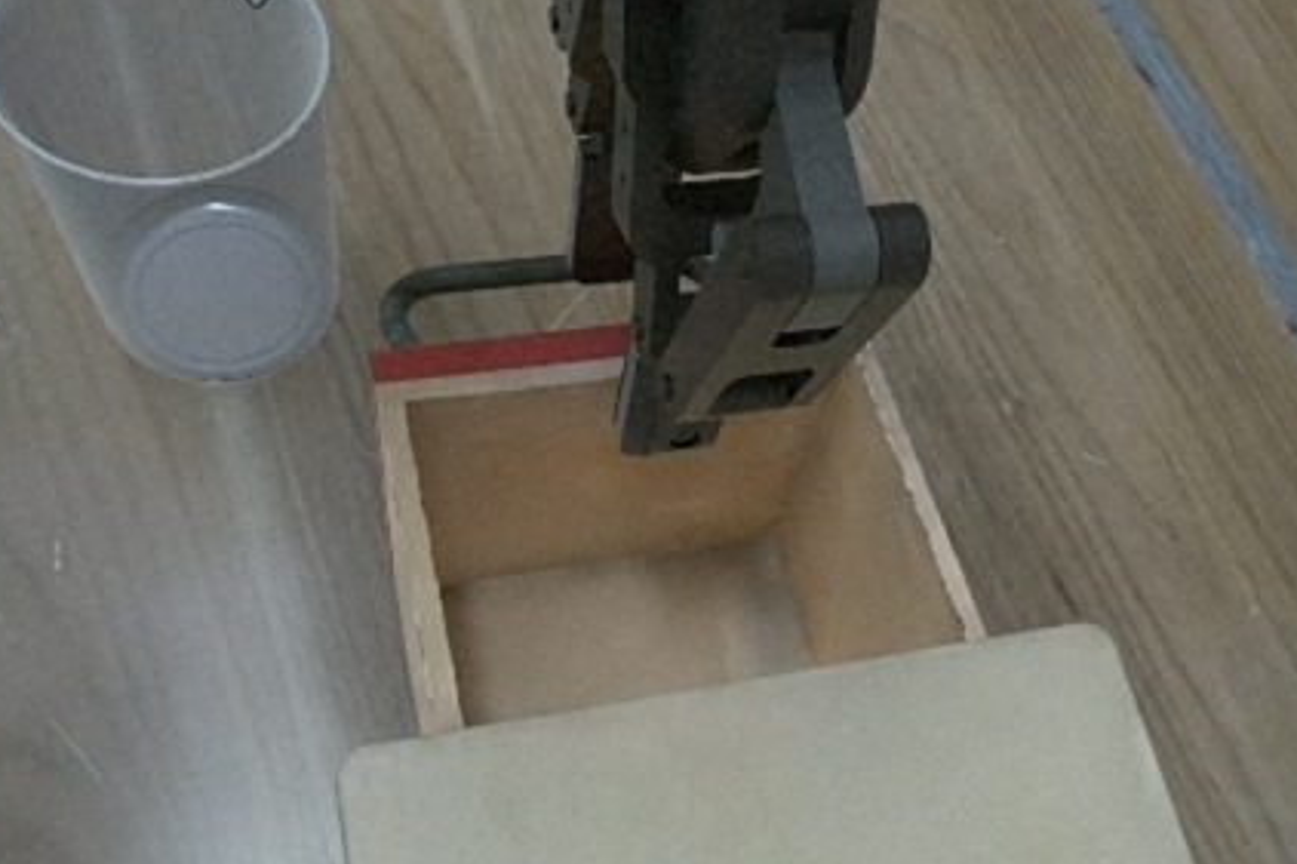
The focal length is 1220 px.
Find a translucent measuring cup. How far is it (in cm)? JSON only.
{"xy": [164, 41], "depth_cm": 31.3}
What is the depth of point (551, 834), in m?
0.207
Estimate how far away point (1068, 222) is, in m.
0.422
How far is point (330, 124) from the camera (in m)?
0.388
